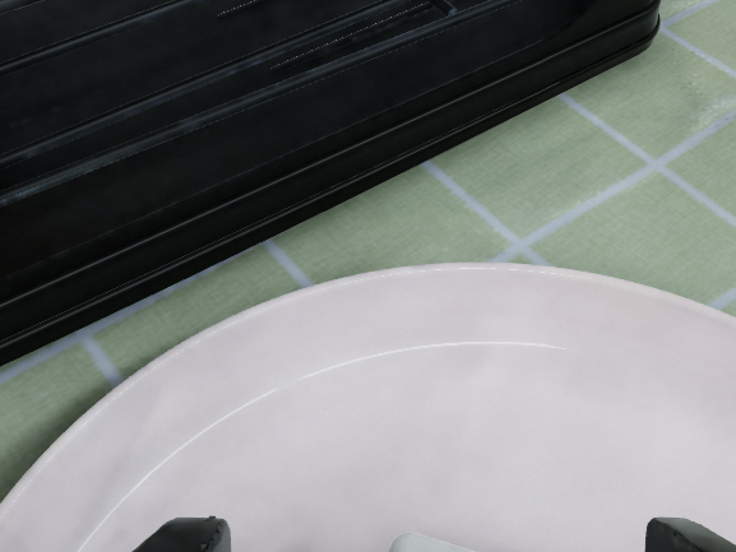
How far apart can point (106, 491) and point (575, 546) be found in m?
0.09

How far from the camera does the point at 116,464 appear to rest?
17.7cm

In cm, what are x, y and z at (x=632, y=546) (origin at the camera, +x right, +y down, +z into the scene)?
(4.8, 4.9, 17.2)

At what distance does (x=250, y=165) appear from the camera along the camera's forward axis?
22.8 cm

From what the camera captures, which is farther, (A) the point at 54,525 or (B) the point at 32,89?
(B) the point at 32,89

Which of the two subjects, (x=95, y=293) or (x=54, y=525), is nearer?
(x=54, y=525)

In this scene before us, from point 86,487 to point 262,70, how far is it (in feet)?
0.41

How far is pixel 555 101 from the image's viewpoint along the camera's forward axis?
262 mm

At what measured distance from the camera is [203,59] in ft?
0.84

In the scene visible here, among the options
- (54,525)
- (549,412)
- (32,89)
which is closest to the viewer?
(54,525)

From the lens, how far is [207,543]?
0.08m

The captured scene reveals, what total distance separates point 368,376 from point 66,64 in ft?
0.41

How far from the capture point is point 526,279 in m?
0.19

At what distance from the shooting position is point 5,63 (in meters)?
0.21

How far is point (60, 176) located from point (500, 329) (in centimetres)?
9.5

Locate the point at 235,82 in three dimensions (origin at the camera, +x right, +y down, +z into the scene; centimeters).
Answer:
(-3.5, -5.1, 24.9)

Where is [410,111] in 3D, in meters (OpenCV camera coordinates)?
(0.010, -0.040, 0.232)

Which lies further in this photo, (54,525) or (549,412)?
(549,412)

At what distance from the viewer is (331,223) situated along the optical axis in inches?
9.13

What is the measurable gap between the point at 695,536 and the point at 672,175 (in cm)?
17.1

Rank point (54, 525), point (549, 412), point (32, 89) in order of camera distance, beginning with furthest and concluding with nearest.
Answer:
point (32, 89)
point (549, 412)
point (54, 525)

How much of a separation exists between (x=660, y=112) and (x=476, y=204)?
6.3cm

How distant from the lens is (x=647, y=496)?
7.04 inches
